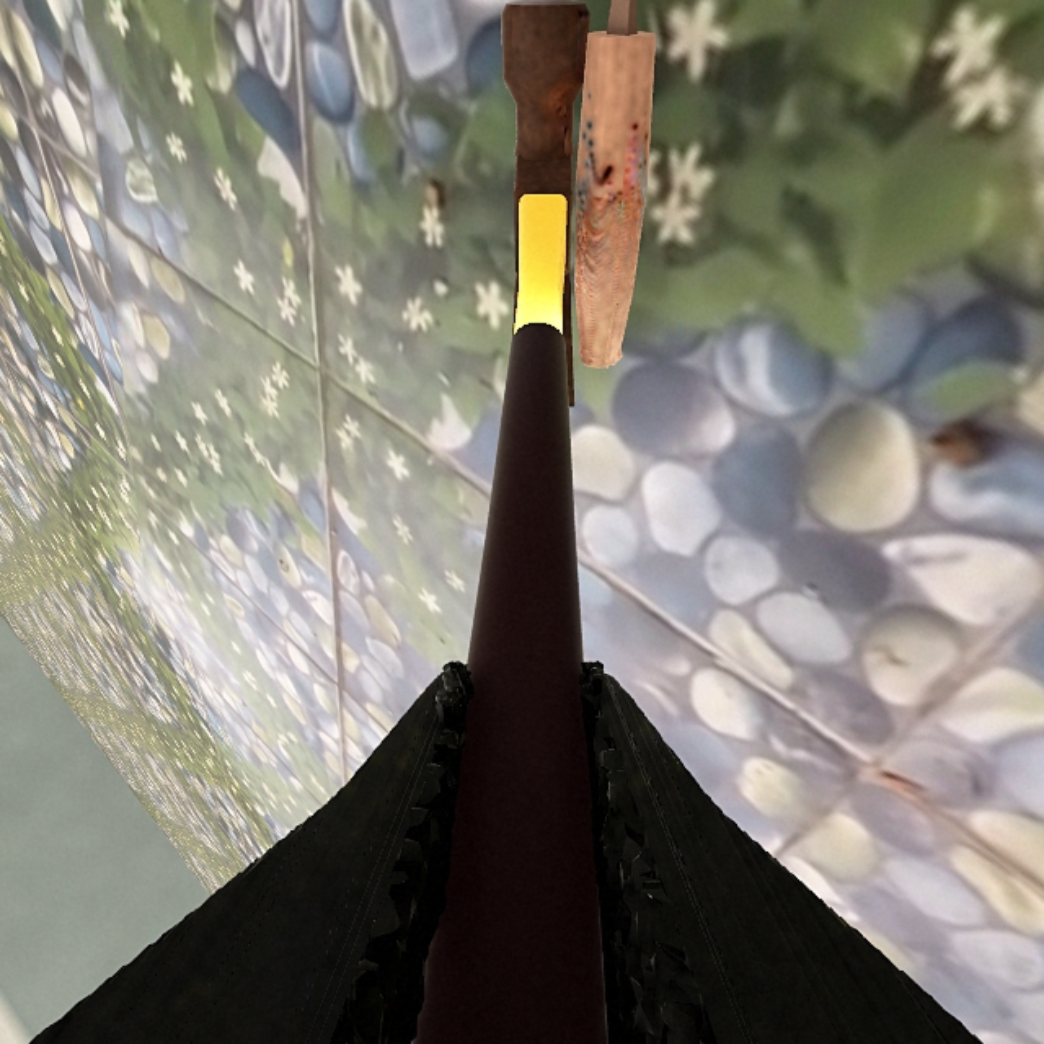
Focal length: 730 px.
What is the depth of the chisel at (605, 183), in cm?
25.7
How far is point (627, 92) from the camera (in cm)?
23.8
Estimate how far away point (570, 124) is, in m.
0.258
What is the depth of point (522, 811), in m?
0.073
